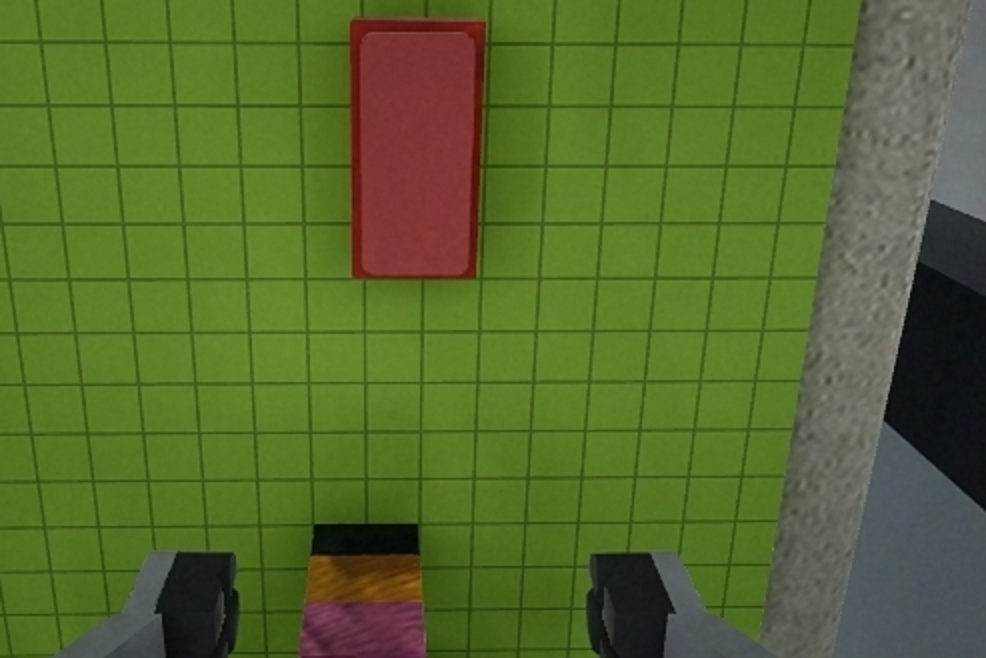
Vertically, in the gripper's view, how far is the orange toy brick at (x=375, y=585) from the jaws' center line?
Jog 5.6 centimeters down.
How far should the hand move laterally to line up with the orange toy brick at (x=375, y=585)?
Just about 0.9 centimeters left.
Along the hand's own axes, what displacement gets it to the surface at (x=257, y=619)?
You'd move 4.8 centimeters left, 9.1 centimeters down and 9.2 centimeters forward.
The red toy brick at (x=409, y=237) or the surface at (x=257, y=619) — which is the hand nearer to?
Pretty sure it's the red toy brick at (x=409, y=237).
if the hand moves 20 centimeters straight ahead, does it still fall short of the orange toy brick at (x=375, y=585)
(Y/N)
N
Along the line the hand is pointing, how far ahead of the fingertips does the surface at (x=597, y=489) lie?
About 9.4 centimeters.
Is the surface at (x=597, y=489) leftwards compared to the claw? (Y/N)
N
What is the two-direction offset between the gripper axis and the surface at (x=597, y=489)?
You'd move 5.7 centimeters right and 4.5 centimeters down.
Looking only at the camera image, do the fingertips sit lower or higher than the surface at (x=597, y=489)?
The fingertips are lower in the camera image.
